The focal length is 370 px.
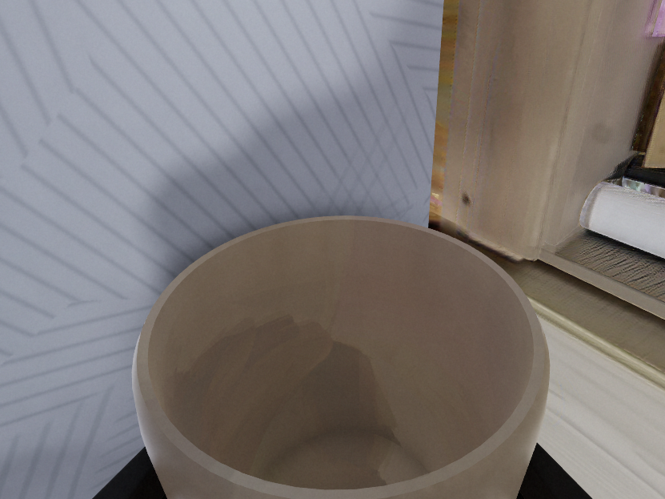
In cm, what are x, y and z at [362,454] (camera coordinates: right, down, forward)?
(1.1, 7.6, 14.3)

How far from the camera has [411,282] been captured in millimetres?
107

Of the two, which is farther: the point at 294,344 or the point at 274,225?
the point at 294,344

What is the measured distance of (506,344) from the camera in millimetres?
78

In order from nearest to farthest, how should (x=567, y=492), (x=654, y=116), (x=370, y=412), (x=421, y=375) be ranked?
(x=567, y=492) < (x=421, y=375) < (x=370, y=412) < (x=654, y=116)

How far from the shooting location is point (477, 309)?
0.294 ft

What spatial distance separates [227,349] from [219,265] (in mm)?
25

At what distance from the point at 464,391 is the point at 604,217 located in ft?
1.290

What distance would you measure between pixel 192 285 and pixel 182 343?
12 millimetres

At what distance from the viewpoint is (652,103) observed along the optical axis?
14.98 inches

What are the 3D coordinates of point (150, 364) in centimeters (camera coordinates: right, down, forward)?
(-3.0, 1.9, 6.4)

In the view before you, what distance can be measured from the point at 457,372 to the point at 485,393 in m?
0.013

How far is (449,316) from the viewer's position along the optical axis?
0.331 ft

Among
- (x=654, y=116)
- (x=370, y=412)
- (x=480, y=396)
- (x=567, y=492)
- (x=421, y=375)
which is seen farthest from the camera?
(x=654, y=116)

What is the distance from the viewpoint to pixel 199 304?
8.9 centimetres

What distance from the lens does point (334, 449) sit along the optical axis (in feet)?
0.476

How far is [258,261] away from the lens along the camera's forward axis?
102 mm

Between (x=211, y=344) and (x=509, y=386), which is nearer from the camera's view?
(x=509, y=386)

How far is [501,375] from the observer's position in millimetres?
81

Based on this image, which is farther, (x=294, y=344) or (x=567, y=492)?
(x=294, y=344)

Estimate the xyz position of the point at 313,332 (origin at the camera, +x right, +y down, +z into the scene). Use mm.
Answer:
(-6, 27, 124)

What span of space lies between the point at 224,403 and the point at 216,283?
36 mm

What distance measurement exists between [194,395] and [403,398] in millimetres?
73
